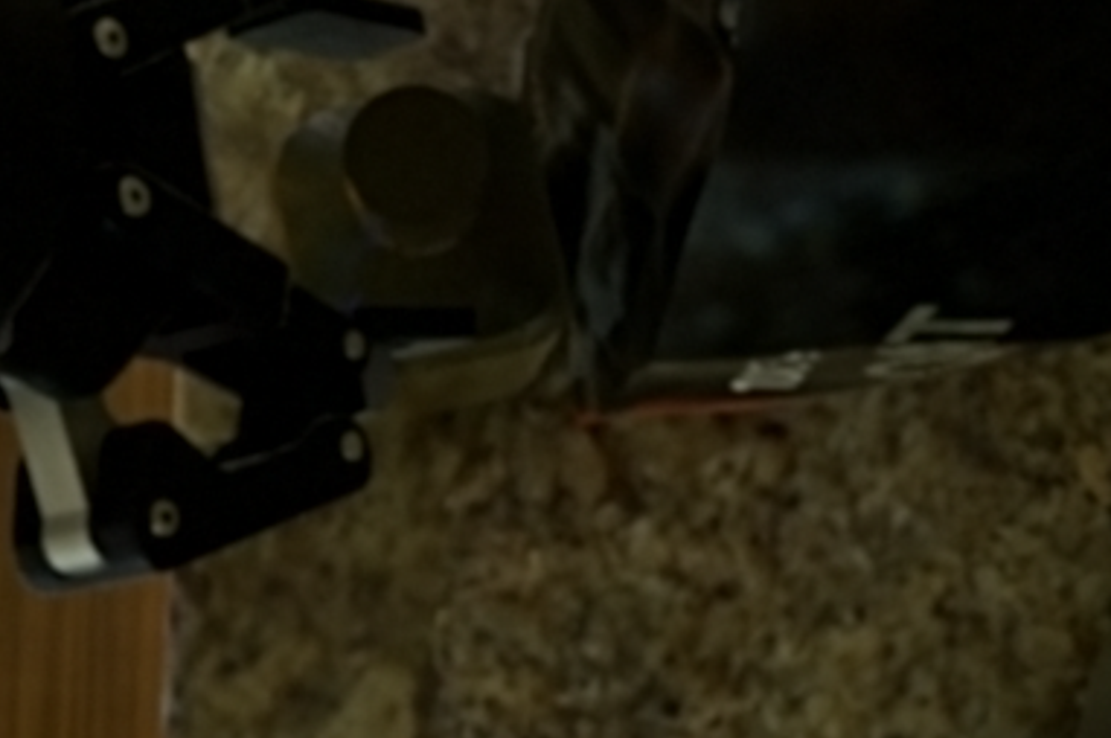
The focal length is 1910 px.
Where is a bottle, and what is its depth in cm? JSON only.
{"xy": [426, 184], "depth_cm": 42.4}
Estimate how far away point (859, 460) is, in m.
0.75
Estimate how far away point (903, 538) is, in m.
0.75
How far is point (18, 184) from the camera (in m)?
0.25
